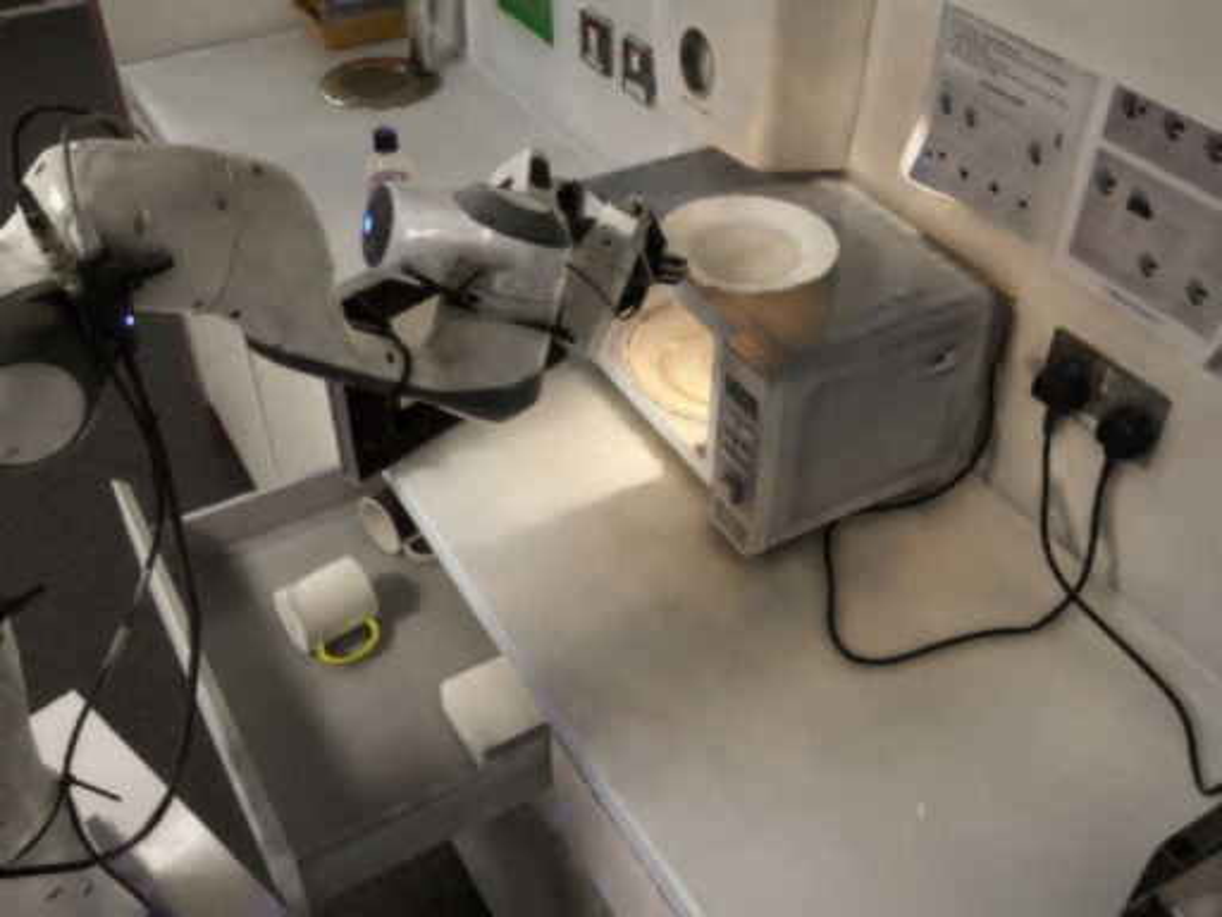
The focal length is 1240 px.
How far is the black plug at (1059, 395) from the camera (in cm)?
121.4
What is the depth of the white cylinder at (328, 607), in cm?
146.8
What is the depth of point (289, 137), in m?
2.069
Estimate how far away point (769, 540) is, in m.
1.312
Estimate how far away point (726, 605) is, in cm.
128.6
